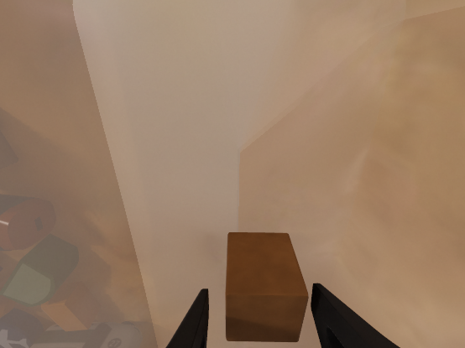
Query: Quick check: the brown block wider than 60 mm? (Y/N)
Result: N
